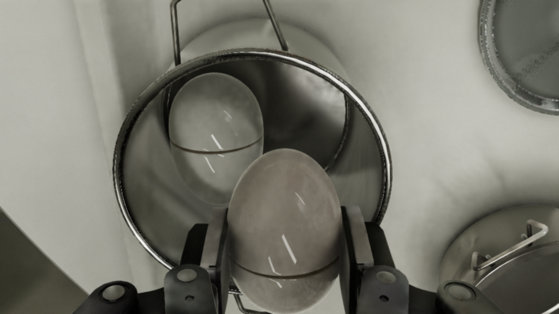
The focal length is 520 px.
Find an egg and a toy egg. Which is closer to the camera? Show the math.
Egg: at (278, 275), depth ≈ 15.8 cm
Toy egg: at (202, 118), depth ≈ 19.9 cm
Comparison: 15.8 < 19.9
Answer: egg
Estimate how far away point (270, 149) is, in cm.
24.7
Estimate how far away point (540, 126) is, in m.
0.246
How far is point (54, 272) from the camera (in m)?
1.182
